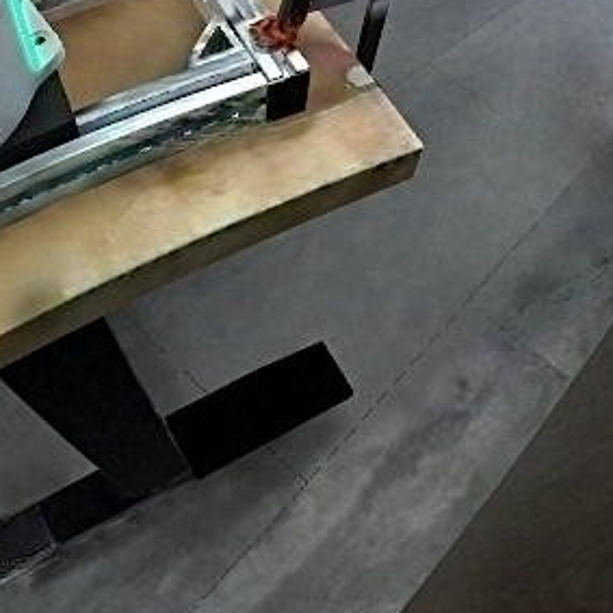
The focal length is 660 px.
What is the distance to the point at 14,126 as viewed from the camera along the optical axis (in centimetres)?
37.5

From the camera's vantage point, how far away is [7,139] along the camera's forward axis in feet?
1.220

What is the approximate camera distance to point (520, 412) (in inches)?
44.80

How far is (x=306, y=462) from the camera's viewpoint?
108.4 cm

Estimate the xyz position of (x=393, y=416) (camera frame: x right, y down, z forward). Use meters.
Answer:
(0.148, 0.191, 1.125)

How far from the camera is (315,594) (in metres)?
0.988

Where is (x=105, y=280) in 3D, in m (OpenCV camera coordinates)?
(-0.125, -0.016, 0.398)

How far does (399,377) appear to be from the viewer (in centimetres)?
115.8

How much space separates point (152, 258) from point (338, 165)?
0.141 meters

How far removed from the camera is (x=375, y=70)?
1.490 m

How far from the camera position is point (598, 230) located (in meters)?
1.328

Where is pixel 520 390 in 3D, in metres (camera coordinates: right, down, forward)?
(0.391, 0.155, 1.156)

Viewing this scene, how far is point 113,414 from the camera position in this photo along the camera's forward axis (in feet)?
2.091
